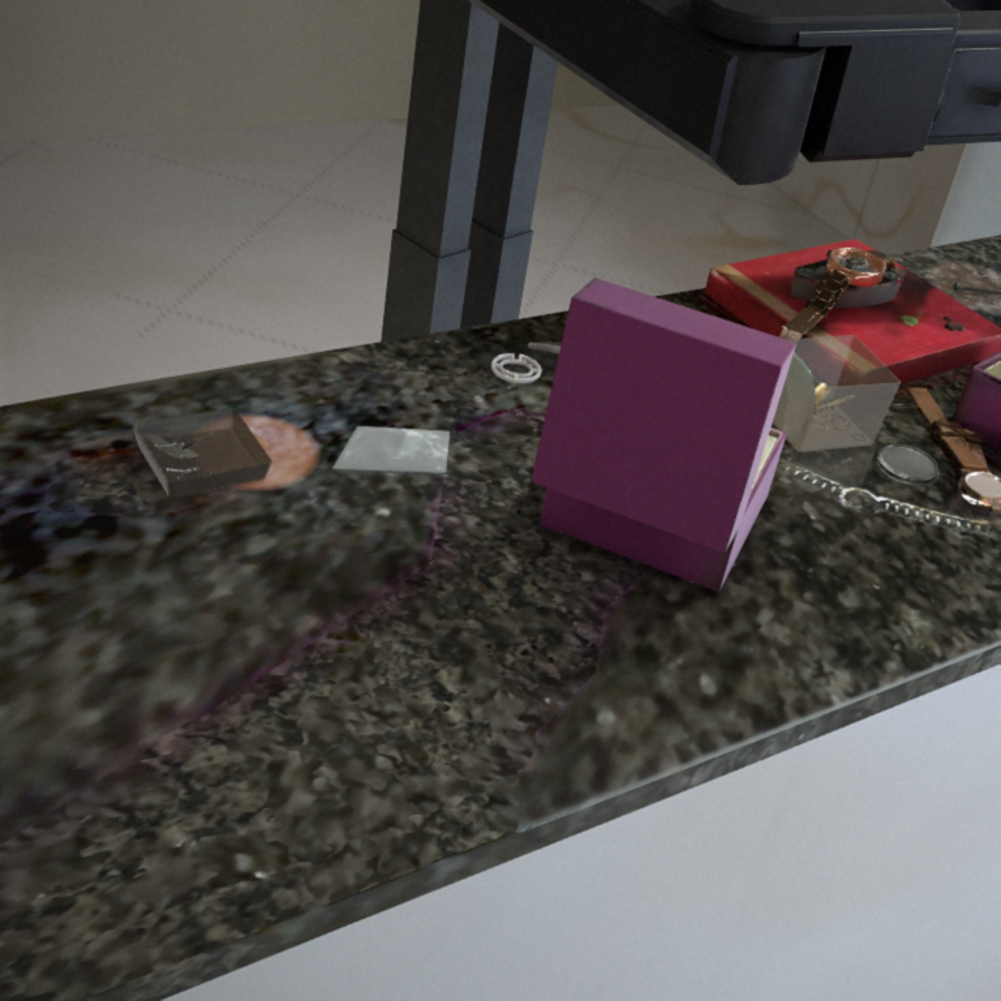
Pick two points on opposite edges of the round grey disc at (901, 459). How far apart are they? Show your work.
Real span ≈ 3.9 cm
Endpoints: (878, 454), (938, 469)
Span in pixels = √((938 − 878)² + (469 − 454)²) = 62 px
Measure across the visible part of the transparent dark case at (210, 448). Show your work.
Real span ≈ 6.4 cm
Endpoints: (148, 461), (257, 439)
Span in pixels = √((257 − 148)² + (461 − 439)²) = 111 px
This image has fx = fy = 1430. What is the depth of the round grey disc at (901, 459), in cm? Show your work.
Distance from the camera = focal length × real span / span in pixels = 1430 × 3.9 / 62 = 90.0 cm
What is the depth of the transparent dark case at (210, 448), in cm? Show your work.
Distance from the camera = focal length × real span / span in pixels = 1430 × 6.4 / 111 = 82.5 cm
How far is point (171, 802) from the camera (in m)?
0.624
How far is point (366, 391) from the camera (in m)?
0.913
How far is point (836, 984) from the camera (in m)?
1.337
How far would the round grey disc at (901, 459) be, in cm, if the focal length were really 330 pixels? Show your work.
Distance from the camera = focal length × real span / span in pixels = 330 × 3.9 / 62 = 20.8 cm
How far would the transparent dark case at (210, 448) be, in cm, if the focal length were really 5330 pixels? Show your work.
Distance from the camera = focal length × real span / span in pixels = 5330 × 6.4 / 111 = 307.3 cm
